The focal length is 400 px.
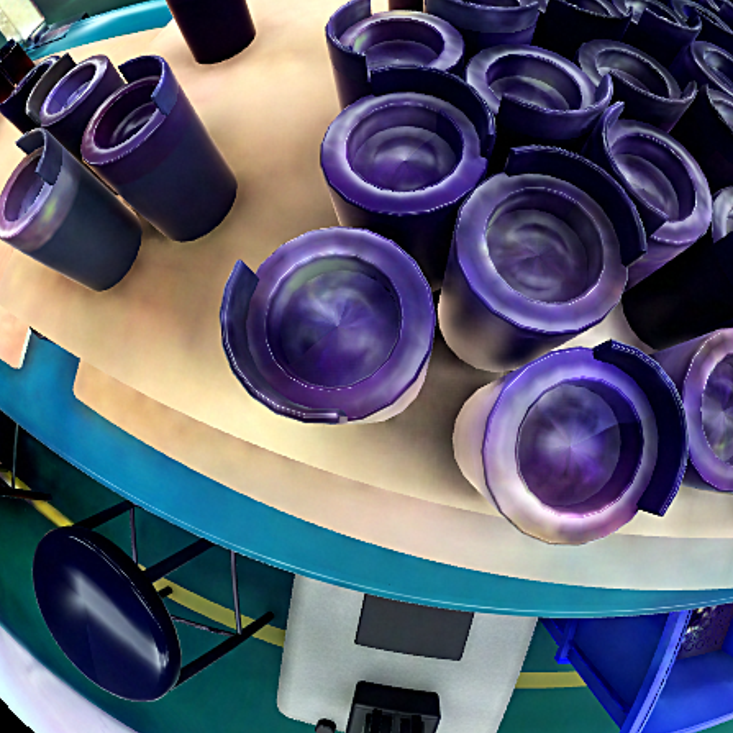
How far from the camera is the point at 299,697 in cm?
63.5

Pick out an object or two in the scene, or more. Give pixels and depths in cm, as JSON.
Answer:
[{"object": "stool", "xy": [122, 610], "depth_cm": 44.3}, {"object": "purple cylinder", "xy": [579, 250], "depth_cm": 6.1}]

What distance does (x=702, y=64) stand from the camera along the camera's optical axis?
0.06 meters

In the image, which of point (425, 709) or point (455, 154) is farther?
point (425, 709)

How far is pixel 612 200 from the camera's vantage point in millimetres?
52

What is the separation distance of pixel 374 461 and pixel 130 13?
1.472 feet

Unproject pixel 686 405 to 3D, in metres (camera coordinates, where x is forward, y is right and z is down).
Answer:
(0.049, 0.050, 0.008)

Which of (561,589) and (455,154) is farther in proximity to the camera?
(561,589)

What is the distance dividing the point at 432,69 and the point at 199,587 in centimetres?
113.1

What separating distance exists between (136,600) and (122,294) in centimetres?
55.6

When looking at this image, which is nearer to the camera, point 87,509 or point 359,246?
point 359,246

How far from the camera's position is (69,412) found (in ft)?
0.59

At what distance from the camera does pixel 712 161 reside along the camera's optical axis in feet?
0.19

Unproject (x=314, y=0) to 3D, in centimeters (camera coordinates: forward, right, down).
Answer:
(12.8, -3.3, -16.4)

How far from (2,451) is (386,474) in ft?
5.37

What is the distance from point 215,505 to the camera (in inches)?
6.42

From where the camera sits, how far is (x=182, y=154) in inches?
3.19

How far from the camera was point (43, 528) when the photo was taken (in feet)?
3.12
